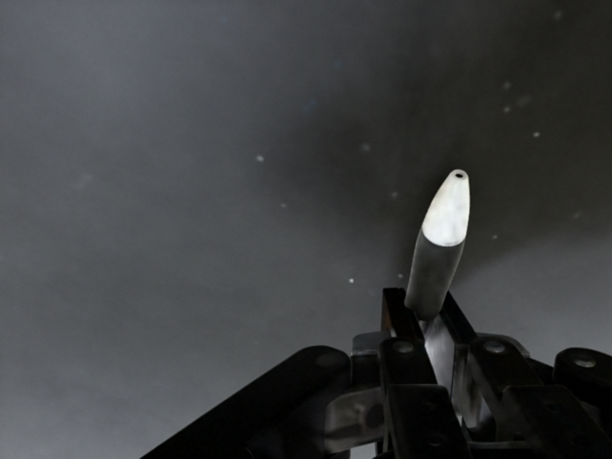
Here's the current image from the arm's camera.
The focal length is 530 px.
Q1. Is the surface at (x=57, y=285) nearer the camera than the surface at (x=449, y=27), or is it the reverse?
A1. the surface at (x=449, y=27)

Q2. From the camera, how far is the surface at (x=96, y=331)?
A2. 211mm

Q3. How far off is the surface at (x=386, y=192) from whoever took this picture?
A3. 155mm

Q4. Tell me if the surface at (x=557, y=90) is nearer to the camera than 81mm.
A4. no

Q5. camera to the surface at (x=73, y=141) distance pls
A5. 142mm

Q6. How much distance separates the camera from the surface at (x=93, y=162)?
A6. 147mm

